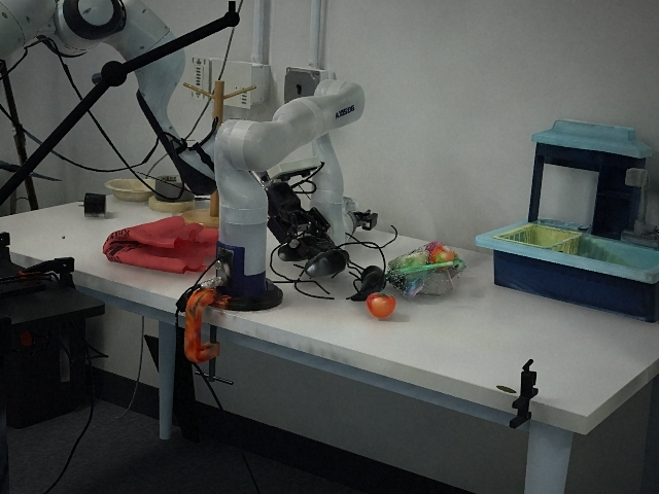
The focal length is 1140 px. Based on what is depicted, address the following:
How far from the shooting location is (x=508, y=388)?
1.85m

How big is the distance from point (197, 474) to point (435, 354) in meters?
1.30

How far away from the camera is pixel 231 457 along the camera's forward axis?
126.13 inches

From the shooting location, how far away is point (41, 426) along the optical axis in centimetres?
332.6

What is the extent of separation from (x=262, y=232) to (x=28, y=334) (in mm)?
496

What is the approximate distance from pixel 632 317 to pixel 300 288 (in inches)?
26.21

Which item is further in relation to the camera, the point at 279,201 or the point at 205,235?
the point at 205,235

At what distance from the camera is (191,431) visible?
3.28m

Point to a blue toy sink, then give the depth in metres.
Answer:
(617, 280), 2.240 metres

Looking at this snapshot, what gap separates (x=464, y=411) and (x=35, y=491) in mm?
1463

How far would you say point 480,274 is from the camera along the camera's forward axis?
98.24 inches

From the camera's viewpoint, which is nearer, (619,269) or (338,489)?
(619,269)

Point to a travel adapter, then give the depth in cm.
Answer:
(92, 204), 275.3 cm

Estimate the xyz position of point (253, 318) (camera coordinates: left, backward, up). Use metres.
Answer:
(0.141, -2.115, -0.133)

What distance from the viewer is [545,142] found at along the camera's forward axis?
247.8 centimetres

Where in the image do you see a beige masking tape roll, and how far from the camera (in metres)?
[162, 207], 2.862 metres

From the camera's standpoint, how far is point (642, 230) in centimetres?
238.1

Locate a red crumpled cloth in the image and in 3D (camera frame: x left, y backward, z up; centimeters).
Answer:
(145, 241), at (38.3, -236.8, 1.2)

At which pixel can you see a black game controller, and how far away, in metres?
(319, 253), 2.282 metres

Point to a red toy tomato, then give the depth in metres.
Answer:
[375, 303], 2.131 metres

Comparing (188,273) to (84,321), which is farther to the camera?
(84,321)

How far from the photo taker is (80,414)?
11.242 ft

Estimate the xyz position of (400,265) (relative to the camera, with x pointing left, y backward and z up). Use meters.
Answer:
(-0.143, -2.298, -0.036)
